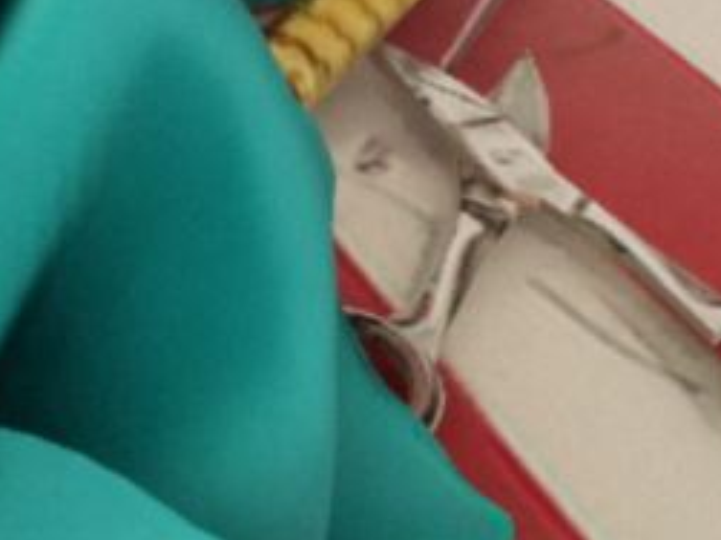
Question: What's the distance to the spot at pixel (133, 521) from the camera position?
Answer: 9.6 centimetres

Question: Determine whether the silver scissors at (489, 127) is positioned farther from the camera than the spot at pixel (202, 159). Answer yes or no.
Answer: yes

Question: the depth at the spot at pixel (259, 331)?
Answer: 12.0 centimetres

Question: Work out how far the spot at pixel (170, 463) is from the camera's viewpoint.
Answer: 11.6 centimetres

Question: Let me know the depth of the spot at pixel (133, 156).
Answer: 11.8 centimetres

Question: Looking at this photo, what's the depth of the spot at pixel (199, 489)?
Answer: 11.5 centimetres

